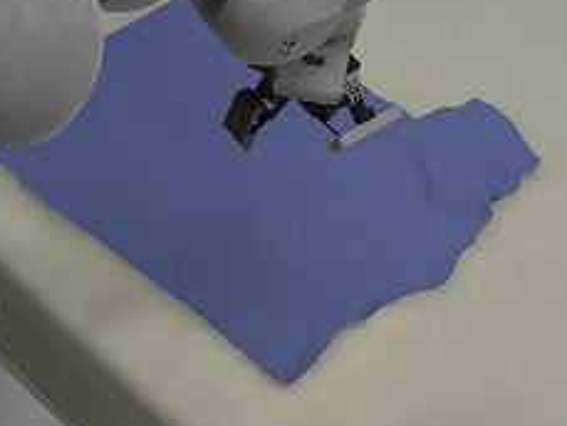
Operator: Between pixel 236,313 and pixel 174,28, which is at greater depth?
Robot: Pixel 174,28.
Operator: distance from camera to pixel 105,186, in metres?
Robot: About 1.4 m.
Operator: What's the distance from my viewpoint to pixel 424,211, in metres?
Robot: About 1.3 m.
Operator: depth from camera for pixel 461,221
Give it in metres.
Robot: About 1.3 m.
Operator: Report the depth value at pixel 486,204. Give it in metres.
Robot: About 1.4 m.
